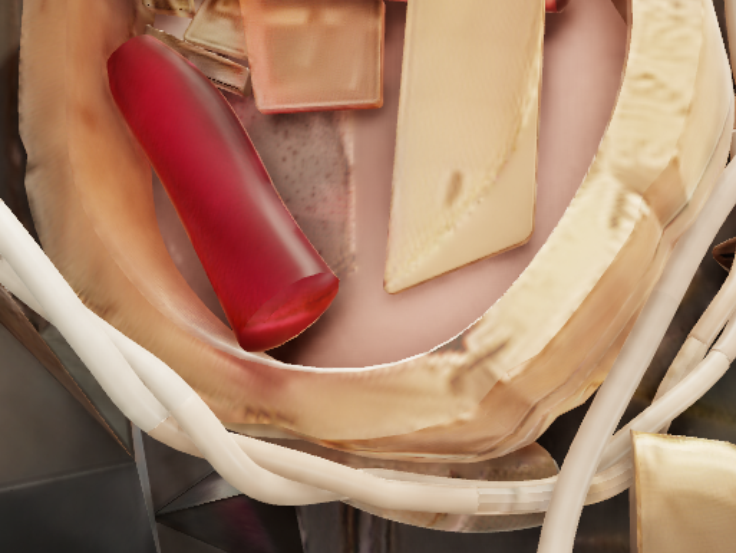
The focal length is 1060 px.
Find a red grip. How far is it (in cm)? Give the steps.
Position in the image: (264, 300)
Endpoints: (174, 208), (262, 162)
Size in the image = √((262 - 174)² + (208 - 162)²) = 99 px
Actual size ≈ 1.6 cm
Distance from the camera = focal length · actual size / size in the image = 1060 · 1.6 / 99 = 17.1 cm
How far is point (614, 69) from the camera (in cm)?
16.8
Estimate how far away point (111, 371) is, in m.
0.115
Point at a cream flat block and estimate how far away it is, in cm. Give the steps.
Position in the image: (484, 99)
Endpoints: (397, 121), (539, 134)
Size in the image = √((539 - 397)² + (134 - 121)²) = 143 px
Actual size ≈ 2.3 cm
Distance from the camera = focal length · actual size / size in the image = 1060 · 2.3 / 143 = 17.0 cm
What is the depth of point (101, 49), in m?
0.187
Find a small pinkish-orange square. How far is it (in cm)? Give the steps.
Position in the image: (349, 50)
Endpoints: (248, 56), (384, 53)
Size in the image = √((384 - 248)² + (56 - 53)²) = 136 px
Actual size ≈ 2.5 cm
Distance from the camera = focal length · actual size / size in the image = 1060 · 2.5 / 136 = 19.5 cm
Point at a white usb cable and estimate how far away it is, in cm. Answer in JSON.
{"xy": [706, 226], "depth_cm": 15.5}
